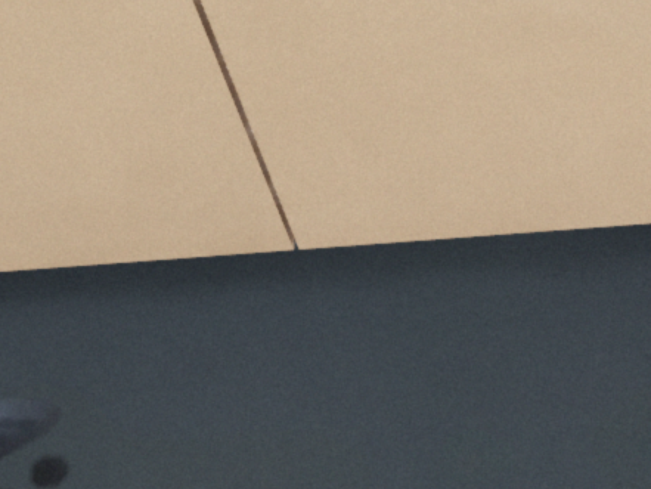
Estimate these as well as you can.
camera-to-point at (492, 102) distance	56.5 cm
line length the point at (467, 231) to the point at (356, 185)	10.2 cm
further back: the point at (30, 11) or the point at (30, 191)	The point at (30, 191)
